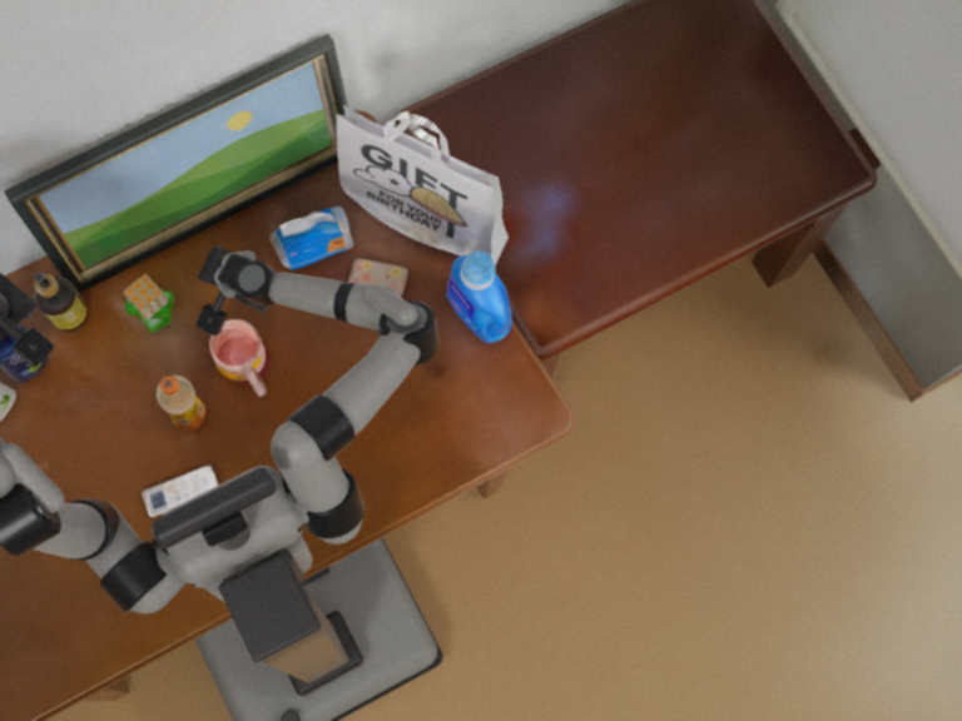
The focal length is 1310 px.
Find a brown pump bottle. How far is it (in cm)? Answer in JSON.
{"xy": [73, 308], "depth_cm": 241.7}
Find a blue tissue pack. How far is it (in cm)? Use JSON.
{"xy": [316, 245], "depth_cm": 252.3}
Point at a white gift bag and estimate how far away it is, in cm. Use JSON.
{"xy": [434, 190], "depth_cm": 236.7}
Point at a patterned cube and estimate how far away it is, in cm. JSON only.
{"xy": [150, 301], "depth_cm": 242.7}
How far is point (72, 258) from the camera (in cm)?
244.5
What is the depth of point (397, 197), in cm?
247.1
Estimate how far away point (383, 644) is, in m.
2.927
